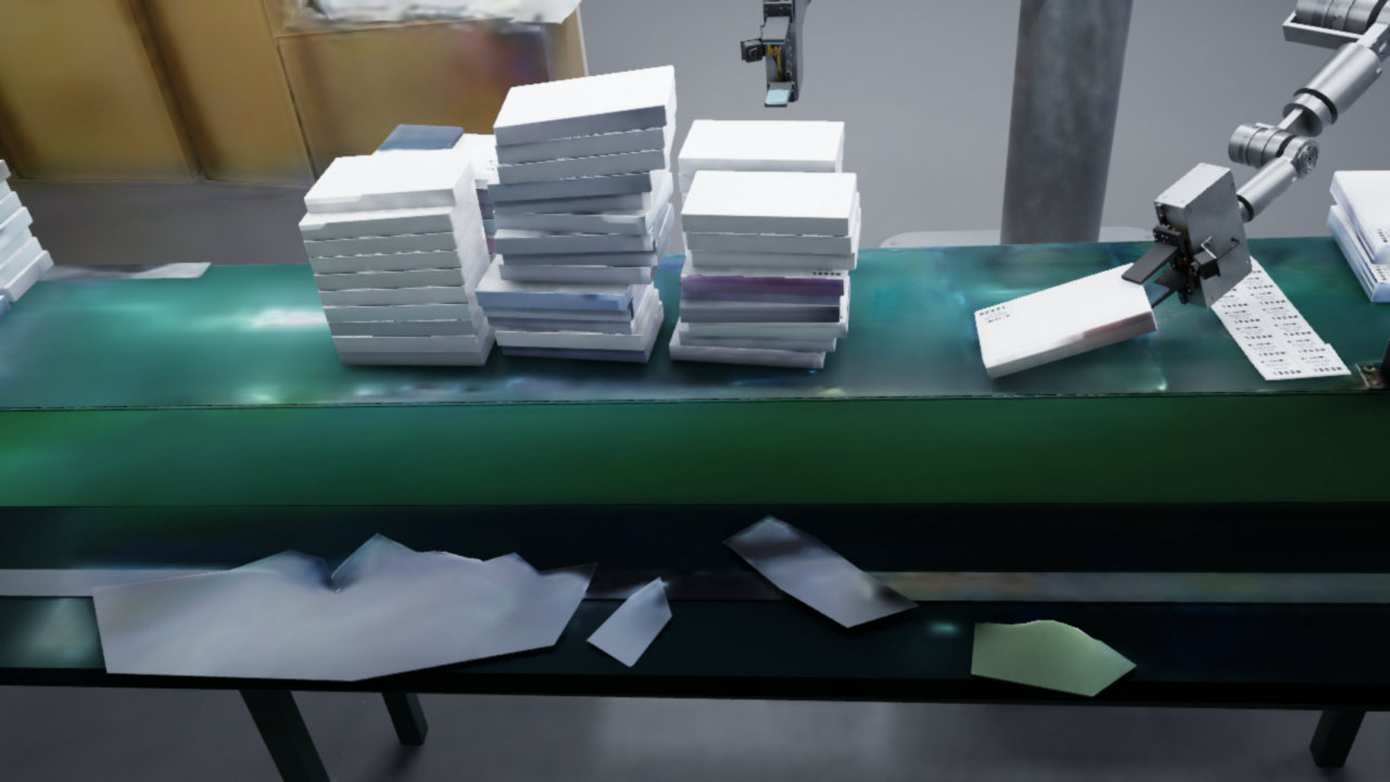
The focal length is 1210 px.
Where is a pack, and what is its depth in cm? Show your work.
Pixel: (1085, 319)
Edges: (980, 345), (1146, 296)
Apparent span = √((1146 - 980)² + (345 - 296)²) = 173 px
Physical span ≈ 19.6 cm
Distance = focal length · physical span / apparent span = 1210 · 19.6 / 173 = 137.1 cm
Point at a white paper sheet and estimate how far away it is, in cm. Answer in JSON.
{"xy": [1272, 336], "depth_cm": 149.5}
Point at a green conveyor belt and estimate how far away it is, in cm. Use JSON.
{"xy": [704, 454], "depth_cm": 141.0}
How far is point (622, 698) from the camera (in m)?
2.049
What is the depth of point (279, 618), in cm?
122.2
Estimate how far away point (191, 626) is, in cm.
122.8
